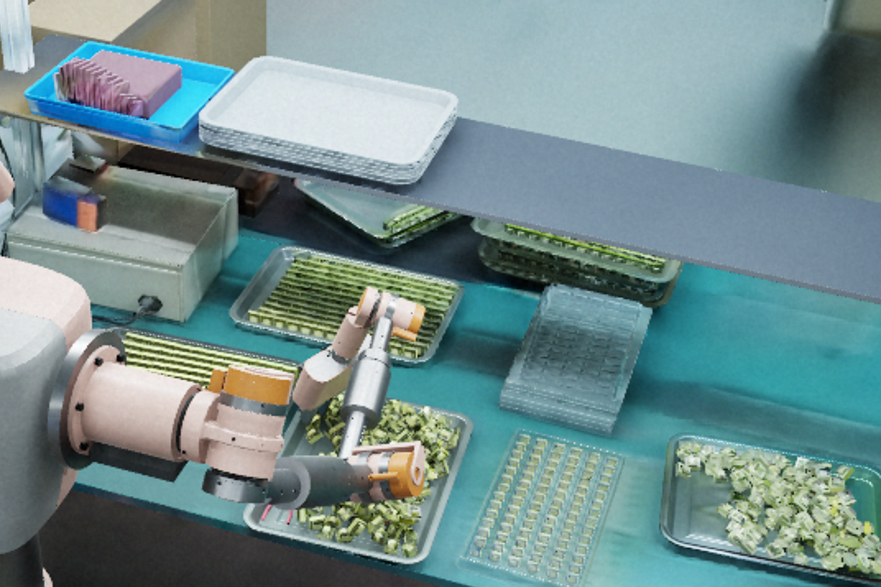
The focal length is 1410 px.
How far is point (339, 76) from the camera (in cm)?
251.5
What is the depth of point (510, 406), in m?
2.47
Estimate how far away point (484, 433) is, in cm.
243.0
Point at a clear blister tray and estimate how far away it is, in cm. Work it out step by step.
Pixel: (477, 566)
Endpoints: (486, 493), (604, 531)
Size in the image = √((604 - 486)² + (531 - 493)²) = 124 px
True size ≈ 20.0 cm
Depth = focal length · true size / size in the image = 1410 · 20.0 / 124 = 227.4 cm
